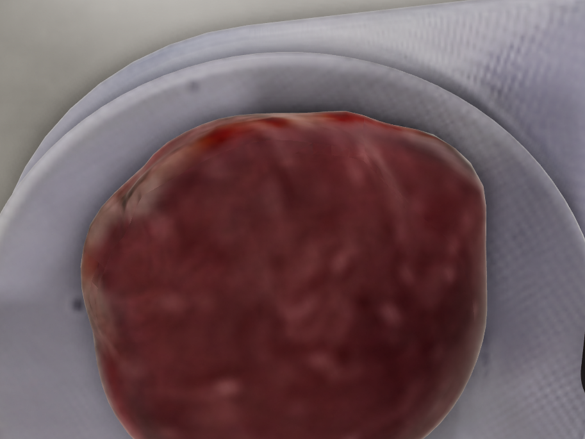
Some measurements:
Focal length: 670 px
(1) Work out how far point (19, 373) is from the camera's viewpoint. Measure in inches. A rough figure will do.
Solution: Around 6 inches.
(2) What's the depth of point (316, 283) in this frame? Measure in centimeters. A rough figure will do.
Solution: Around 10 centimeters.
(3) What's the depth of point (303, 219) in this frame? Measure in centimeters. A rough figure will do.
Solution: Around 10 centimeters.
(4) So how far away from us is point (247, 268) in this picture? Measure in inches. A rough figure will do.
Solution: Around 4 inches.
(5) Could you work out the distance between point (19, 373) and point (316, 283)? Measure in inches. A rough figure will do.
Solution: Around 3 inches.
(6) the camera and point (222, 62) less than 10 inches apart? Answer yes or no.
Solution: Yes.
